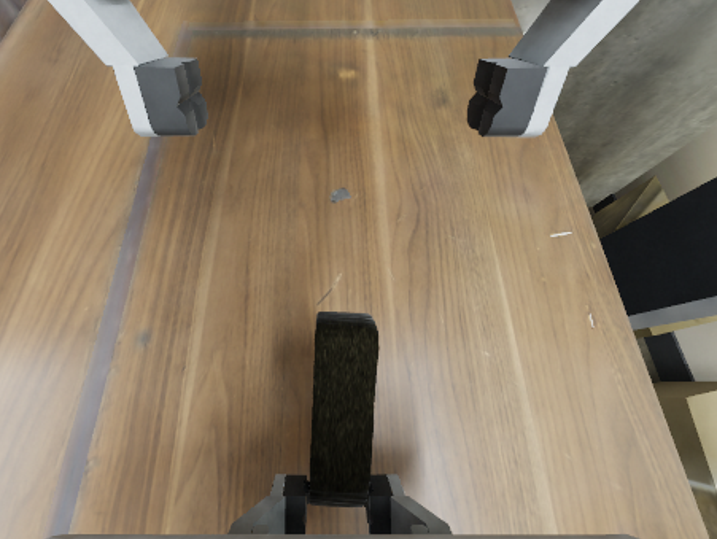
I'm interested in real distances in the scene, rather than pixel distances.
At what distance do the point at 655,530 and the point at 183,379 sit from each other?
374 mm

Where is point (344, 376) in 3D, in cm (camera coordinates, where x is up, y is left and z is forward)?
(-3.9, 0.7, 13.3)

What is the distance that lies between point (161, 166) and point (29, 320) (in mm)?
192

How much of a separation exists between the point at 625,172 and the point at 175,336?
4.801 feet

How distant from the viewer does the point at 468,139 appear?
0.392 metres

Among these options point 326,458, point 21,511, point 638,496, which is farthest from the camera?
point 638,496

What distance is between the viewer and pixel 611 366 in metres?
0.326

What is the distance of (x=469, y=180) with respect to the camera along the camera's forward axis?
374 mm

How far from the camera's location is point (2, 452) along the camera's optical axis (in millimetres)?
251

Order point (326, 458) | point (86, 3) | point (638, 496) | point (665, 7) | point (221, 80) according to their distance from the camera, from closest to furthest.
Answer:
point (86, 3)
point (326, 458)
point (638, 496)
point (221, 80)
point (665, 7)

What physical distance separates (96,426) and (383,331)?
25.0 cm

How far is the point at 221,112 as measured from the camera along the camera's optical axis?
1.220 ft

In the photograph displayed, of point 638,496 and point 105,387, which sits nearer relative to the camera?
point 105,387

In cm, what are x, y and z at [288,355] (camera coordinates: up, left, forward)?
(-7.2, 6.5, 29.7)

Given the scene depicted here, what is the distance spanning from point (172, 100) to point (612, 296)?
15.62 inches

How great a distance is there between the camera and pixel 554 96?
8.2cm

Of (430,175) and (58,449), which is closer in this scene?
(58,449)

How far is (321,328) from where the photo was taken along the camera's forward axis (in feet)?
0.428

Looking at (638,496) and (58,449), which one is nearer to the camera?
(58,449)

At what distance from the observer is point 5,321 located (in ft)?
0.907

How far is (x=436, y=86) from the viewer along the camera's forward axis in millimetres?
415

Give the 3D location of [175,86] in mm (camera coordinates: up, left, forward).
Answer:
(44, 45, 71)

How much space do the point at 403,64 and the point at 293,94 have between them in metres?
0.155
